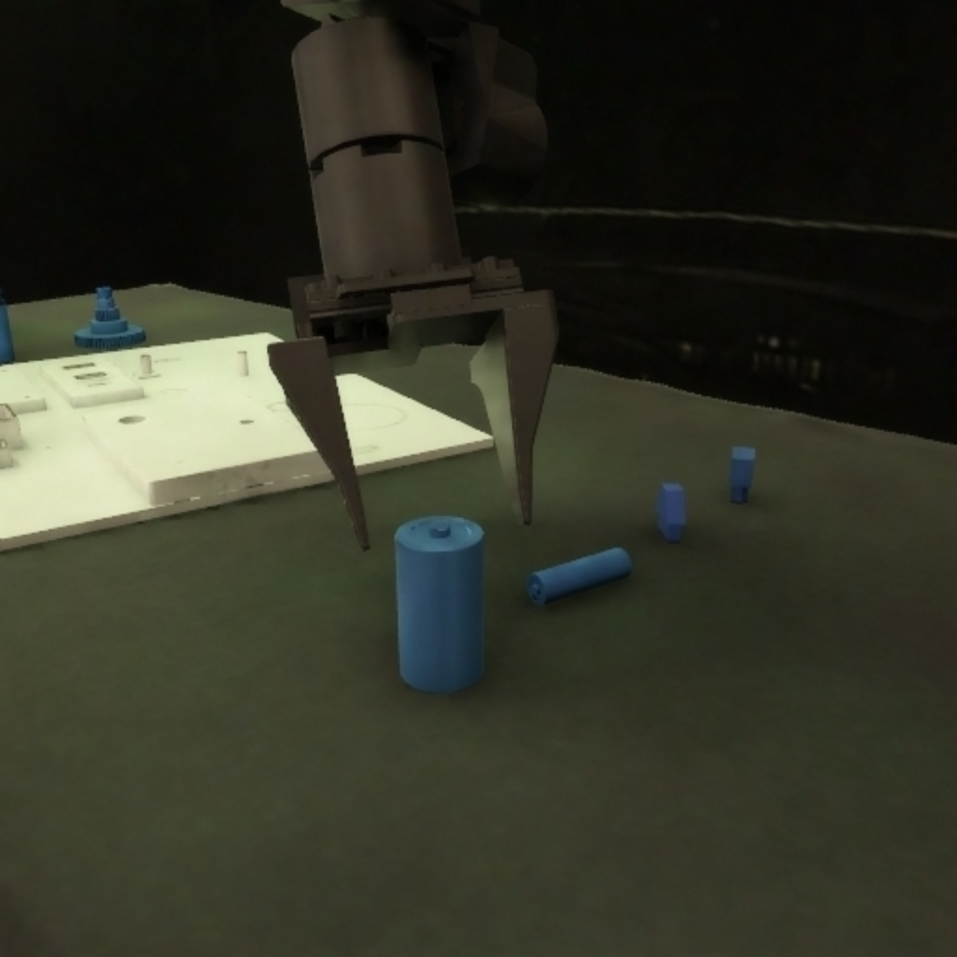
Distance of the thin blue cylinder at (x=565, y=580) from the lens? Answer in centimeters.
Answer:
Roughly 43.1 centimetres from the viewpoint.
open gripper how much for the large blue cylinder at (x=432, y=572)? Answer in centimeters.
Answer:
3.1 centimetres
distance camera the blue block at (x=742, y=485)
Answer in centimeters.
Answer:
The camera is 53.7 centimetres from the blue block at (x=742, y=485).
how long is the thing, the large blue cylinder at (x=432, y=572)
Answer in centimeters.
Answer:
around 6.6 centimetres
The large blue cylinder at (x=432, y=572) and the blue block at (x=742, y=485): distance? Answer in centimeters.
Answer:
The distance is about 24.7 centimetres.
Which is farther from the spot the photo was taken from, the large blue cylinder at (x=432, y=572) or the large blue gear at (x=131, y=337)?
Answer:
The large blue gear is the farther one.
